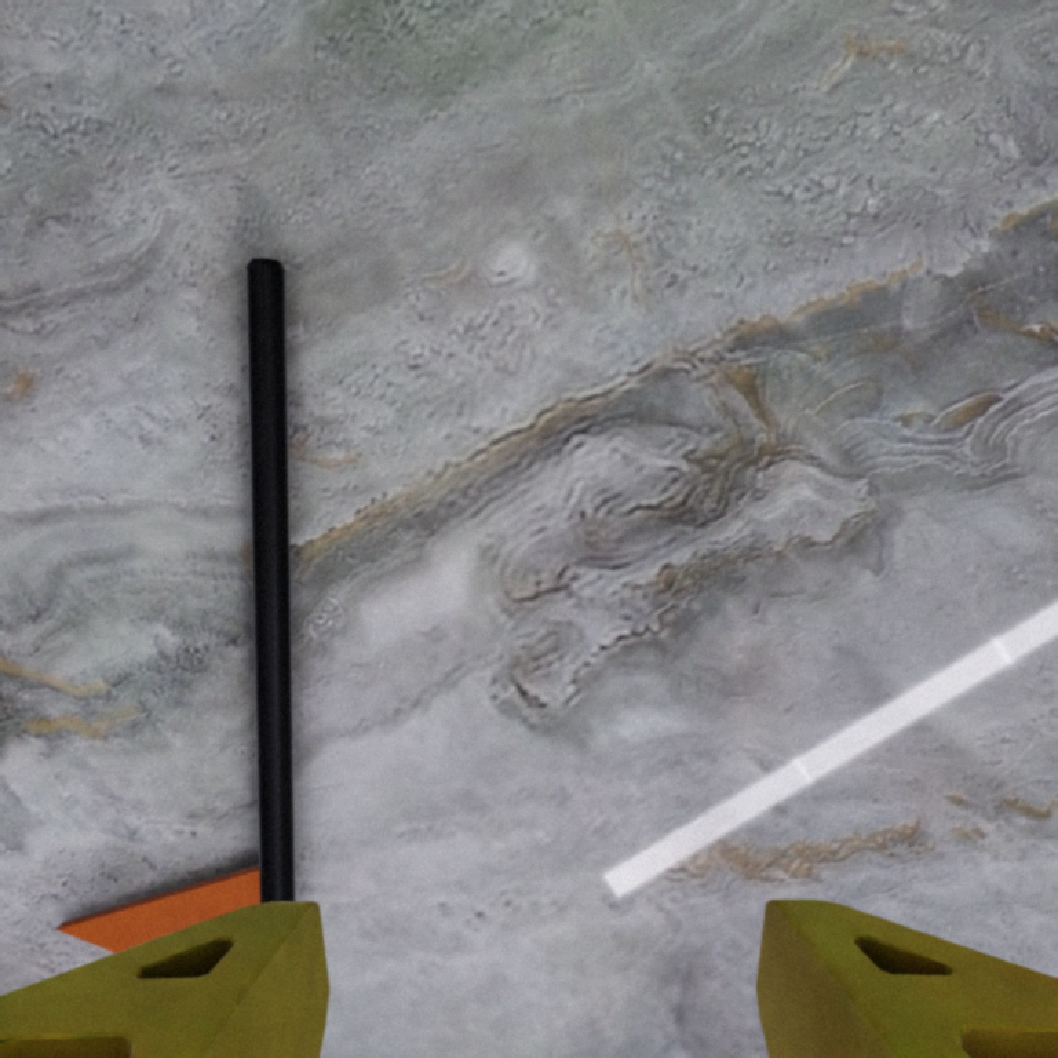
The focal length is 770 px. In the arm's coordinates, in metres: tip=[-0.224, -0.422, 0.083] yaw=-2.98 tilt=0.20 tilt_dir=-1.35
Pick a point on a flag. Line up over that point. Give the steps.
Flag: at (266, 375)
Where the gripper would land: (538, 630)
Offset right in the picture: about -0.062 m
Offset up in the picture: about 0.061 m
Picture right, in the arm's axes = (cos(yaw), sin(yaw)) = (cos(-2.98), sin(-2.98)) = (-0.987, -0.161)
Picture up, in the arm's axes = (-sin(yaw), cos(yaw)) = (0.161, -0.987)
Move = offset right * picture right + offset up * picture up = -0.062 * (-0.987, -0.161) + 0.061 * (0.161, -0.987) = (0.071, -0.050) m
Goal = tip + move = (-0.224, -0.422) + (0.071, -0.050) = (-0.153, -0.472) m
Distance to move = sqrt(0.071^2 + (-0.050)^2) = 0.087 m
Lined up already (within 0.02 m)? 0.087 >= 0.02, so no
